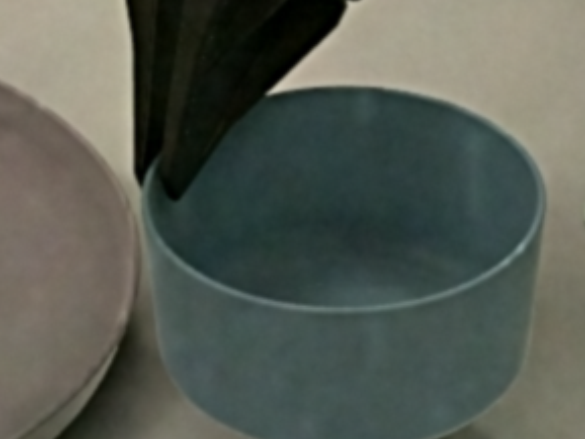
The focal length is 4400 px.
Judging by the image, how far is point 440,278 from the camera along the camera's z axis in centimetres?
128.4

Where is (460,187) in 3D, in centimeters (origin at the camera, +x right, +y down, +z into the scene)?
(4.9, -0.9, 127.4)

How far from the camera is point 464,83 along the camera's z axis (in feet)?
4.743

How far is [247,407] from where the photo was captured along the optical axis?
3.975 feet

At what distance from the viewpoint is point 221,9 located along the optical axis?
1.225 m

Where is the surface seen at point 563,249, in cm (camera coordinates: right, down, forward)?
(8.4, 0.9, 136.6)

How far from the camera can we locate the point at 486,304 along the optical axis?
1.199 meters

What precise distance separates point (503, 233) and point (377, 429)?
0.086 meters

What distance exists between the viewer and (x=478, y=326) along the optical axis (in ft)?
3.943

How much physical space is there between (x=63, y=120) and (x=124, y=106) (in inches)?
2.12

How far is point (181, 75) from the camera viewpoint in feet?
4.035

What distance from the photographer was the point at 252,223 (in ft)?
4.220

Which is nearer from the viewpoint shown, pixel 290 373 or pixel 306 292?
pixel 290 373

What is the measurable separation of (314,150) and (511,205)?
0.209ft

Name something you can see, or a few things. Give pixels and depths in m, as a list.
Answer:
- blue bowl [397, 310]: 1.183 m

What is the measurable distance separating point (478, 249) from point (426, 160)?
1.18 inches
